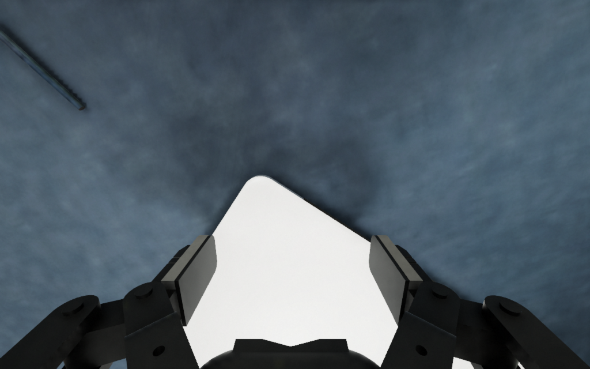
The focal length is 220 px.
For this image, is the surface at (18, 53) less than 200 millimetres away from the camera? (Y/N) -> Y
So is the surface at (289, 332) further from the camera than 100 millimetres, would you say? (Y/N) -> Y
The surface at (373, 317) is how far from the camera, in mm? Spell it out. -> one hundred fifty-six millimetres
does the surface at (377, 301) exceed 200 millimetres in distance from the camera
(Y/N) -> N
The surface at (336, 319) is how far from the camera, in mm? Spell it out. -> one hundred fifty-seven millimetres
